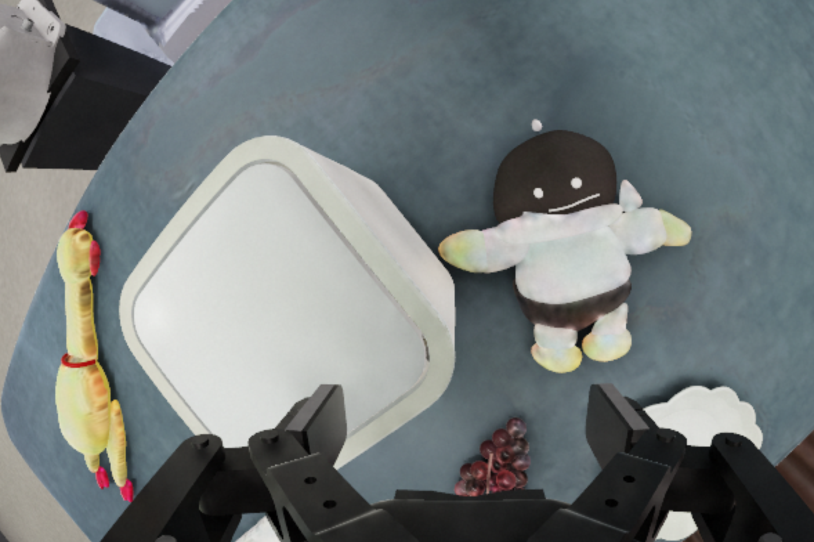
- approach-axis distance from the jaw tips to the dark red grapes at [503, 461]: 16 centimetres.
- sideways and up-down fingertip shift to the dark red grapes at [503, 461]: Right: 3 centimetres; down: 13 centimetres.
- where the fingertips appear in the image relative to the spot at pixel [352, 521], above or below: Above.
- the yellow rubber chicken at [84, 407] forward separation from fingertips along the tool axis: 14 centimetres.
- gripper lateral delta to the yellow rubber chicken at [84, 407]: Left: 38 centimetres.
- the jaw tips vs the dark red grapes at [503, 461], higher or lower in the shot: Higher.
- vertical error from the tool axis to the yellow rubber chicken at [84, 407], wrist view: Down: 10 centimetres.
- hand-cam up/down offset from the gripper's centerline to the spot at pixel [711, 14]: Up: 26 centimetres.
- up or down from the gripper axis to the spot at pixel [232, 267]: Up.
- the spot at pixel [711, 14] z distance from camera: 27 centimetres.
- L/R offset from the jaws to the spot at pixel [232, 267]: Left: 10 centimetres.
